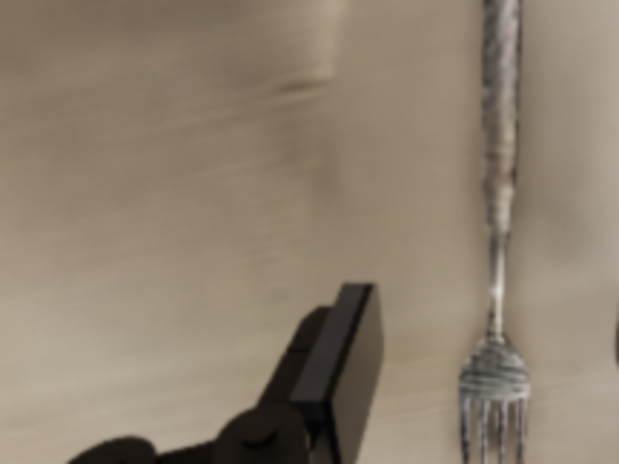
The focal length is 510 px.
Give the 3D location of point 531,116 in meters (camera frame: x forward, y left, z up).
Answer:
(0.117, -0.056, 0.030)

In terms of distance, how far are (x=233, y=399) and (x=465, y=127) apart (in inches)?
4.79

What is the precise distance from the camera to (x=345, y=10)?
12.1 centimetres

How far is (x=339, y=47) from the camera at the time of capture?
12.6 cm

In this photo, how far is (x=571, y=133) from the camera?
0.379ft

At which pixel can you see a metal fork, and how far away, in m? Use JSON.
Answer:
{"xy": [497, 376], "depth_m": 0.153}

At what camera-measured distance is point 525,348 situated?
0.485ft

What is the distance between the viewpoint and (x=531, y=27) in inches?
4.27

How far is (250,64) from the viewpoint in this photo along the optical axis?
13.4 cm

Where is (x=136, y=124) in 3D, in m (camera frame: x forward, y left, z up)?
(0.151, 0.038, 0.028)

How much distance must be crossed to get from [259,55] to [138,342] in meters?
0.102

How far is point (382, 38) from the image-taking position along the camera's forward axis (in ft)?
0.398

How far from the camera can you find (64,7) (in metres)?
0.142
